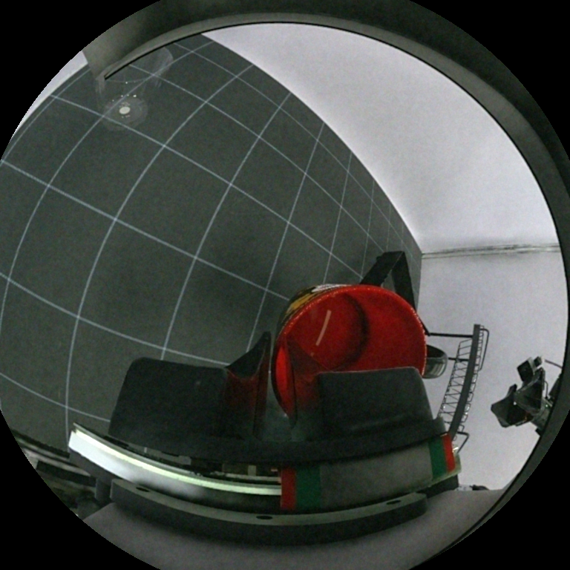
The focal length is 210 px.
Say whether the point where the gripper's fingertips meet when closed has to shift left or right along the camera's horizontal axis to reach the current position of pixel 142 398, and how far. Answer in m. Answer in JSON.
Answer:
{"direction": "left", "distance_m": 0.019}

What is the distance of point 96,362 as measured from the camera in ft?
0.50

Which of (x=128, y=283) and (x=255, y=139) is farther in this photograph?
(x=255, y=139)

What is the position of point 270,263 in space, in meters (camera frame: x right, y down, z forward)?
(-0.020, -0.030, 0.293)

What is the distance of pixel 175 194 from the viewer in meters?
0.21

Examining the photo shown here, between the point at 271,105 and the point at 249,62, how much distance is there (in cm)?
13.3

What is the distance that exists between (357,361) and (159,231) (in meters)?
0.26

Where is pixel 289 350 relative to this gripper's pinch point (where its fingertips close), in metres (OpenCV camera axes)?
(0.007, 0.003, -0.038)

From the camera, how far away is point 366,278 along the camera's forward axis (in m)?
0.39

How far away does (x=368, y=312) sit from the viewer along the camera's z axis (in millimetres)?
203

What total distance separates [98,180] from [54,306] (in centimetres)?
14.0

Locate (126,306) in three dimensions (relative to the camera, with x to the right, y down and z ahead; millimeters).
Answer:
(-163, 23, 178)

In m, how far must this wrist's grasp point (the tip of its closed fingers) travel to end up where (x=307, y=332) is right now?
0.09

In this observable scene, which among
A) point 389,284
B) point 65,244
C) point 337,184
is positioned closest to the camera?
point 65,244

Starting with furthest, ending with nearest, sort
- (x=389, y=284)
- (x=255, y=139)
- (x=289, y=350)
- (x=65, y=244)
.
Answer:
(x=389, y=284)
(x=255, y=139)
(x=65, y=244)
(x=289, y=350)

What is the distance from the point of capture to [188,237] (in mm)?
222

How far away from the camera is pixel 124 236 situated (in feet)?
0.58

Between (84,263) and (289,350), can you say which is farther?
(84,263)

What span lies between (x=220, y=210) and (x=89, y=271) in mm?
169

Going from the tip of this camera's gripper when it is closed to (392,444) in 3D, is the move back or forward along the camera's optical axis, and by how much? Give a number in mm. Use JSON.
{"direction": "back", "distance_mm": 118}

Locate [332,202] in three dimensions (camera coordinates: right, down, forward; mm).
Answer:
(90, -156, 382)

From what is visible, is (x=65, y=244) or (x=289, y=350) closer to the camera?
(x=289, y=350)

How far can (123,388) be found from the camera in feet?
0.09

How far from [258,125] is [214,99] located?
3.39 inches

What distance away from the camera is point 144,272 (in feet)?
0.63

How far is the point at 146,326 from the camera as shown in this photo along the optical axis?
0.627 feet

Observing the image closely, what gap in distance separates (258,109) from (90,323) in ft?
1.28
